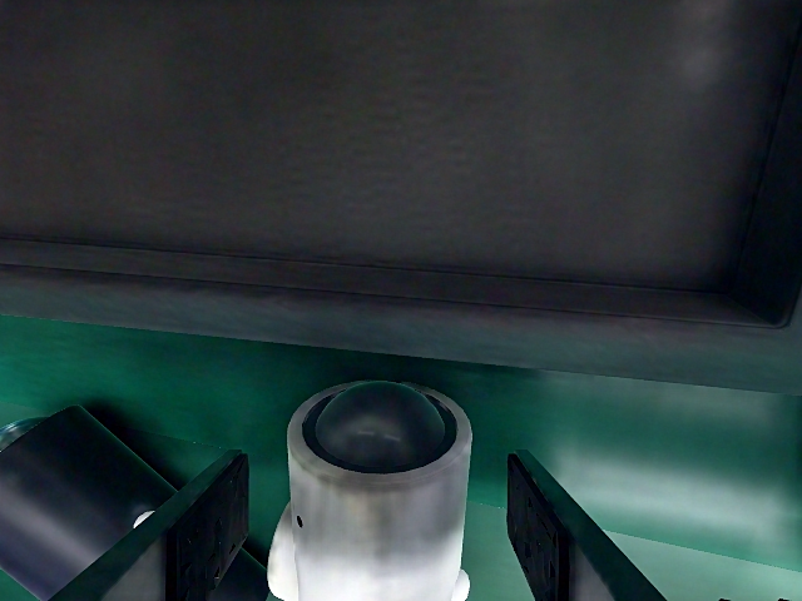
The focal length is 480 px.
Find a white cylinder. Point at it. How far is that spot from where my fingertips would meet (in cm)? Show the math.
Where the fingertips would meet: at (378, 493), depth: about 13.7 cm
White cylinder: at (379, 520), depth: about 11.6 cm
Ahead = object depth - fingertip depth = 11.6 - 13.7 = -2.1 cm
Right of the fingertips: about 0.1 cm
Down from the fingertips: about -0.2 cm
Total distance = sqrt(ahead^2 + right^2 + down^2) = sqrt((-2.1)^2 + 0.1^2 + (-0.2)^2) = 2.1 cm
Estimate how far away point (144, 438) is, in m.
0.190
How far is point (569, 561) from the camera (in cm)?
9.2
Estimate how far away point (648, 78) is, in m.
0.114
